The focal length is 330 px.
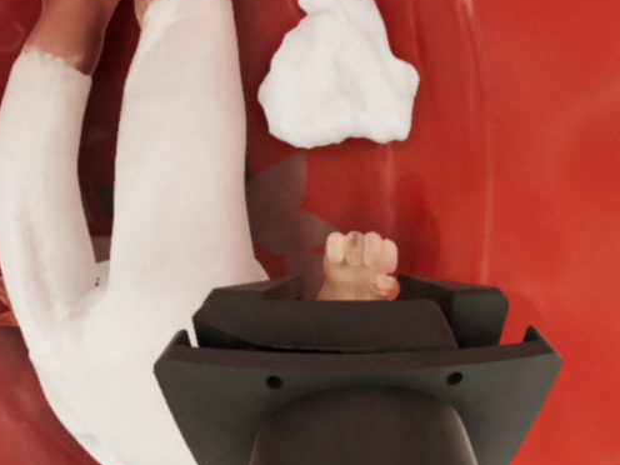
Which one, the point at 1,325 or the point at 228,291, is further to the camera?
the point at 1,325

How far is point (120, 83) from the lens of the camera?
14.8cm

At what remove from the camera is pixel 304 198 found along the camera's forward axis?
0.193 metres

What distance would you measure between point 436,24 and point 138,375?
0.221 m

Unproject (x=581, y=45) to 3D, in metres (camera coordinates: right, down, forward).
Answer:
(0.106, -0.077, 0.084)

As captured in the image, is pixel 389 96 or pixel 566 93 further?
pixel 389 96

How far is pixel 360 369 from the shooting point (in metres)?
0.064

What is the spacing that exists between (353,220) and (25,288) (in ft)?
0.608

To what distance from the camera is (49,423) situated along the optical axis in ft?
0.614

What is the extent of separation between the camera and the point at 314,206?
19.6 cm

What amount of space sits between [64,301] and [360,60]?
17.9 centimetres

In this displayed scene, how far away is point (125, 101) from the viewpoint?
10.4cm

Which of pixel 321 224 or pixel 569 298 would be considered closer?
pixel 569 298

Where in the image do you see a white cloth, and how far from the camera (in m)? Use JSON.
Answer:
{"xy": [329, 69], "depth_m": 0.147}

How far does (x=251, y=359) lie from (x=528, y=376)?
0.217 feet

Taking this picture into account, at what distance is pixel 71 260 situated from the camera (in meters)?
0.126

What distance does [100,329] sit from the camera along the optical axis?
0.366ft

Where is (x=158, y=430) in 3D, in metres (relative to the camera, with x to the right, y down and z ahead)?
(-0.076, 0.094, 0.128)
